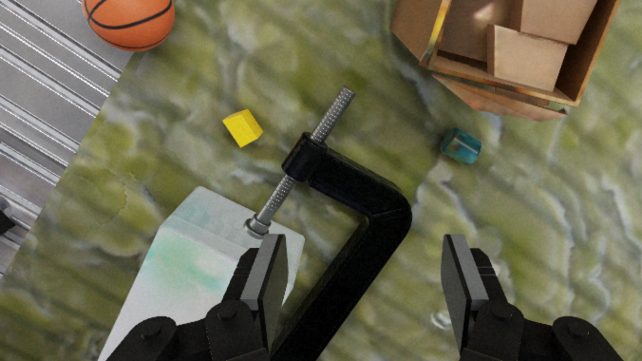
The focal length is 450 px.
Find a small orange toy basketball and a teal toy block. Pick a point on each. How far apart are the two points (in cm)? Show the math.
Small orange toy basketball: at (135, 2), depth ≈ 31.3 cm
Teal toy block: at (465, 153), depth ≈ 38.1 cm
Offset across the image ≈ 26.6 cm
Depth offset = 38.1 - 31.3 = 6.8 cm
Straight-line distance = √(offset across the image² + depth offset²) = √(26.6² + 6.8²) = 27.5 cm
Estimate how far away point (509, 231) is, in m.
0.43
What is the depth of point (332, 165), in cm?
37.1
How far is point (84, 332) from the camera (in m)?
0.46
